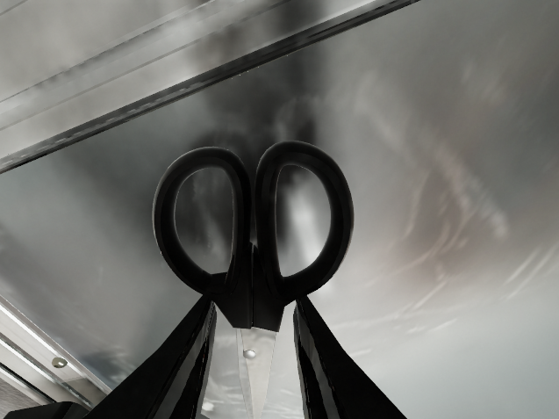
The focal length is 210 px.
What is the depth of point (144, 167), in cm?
10.0
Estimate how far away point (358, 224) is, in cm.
11.2
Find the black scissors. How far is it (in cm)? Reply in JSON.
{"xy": [244, 299], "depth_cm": 8.5}
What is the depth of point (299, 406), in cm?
19.0
